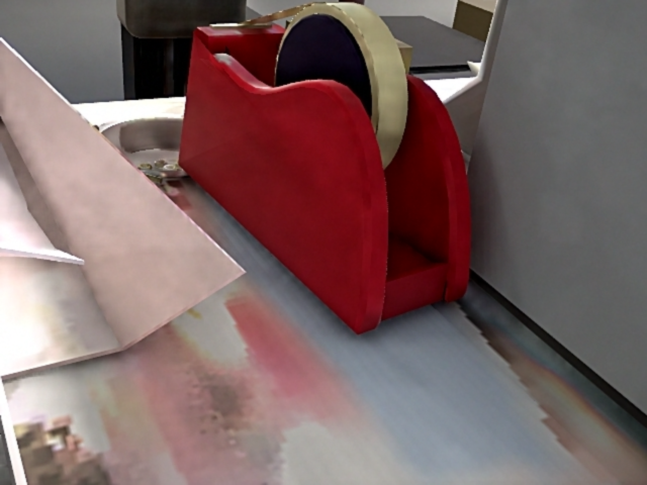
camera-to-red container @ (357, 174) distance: 28.7 cm
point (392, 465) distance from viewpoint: 24.5 cm
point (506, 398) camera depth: 28.3 cm
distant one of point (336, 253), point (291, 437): point (336, 253)
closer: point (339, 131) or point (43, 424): point (43, 424)
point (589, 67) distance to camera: 26.8 cm
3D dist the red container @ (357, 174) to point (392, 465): 11.9 cm
